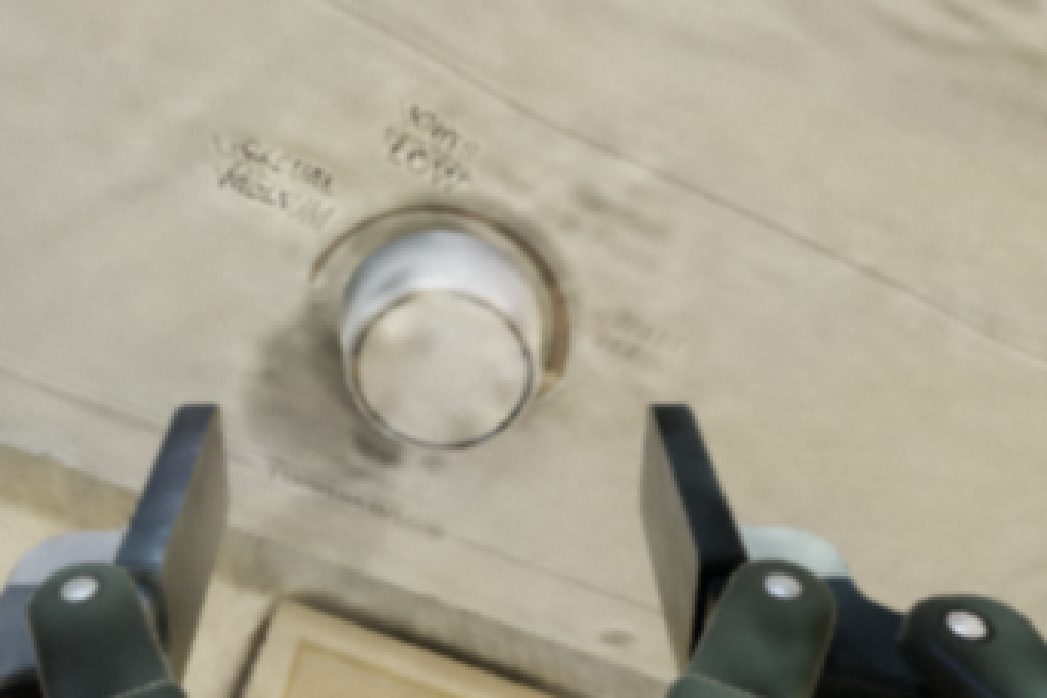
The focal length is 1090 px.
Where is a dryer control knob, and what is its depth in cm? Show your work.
Position in the image: (433, 378)
Edge pixels: (439, 229), (439, 453)
Span in the image = 453 - 229 = 224 px
Real span: about 4.1 cm
Distance = focal length * real span / span in the image = 1090 * 4.1 / 224 = 20.0 cm
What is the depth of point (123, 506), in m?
0.280
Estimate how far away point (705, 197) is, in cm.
19.6
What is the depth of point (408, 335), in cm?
18.7
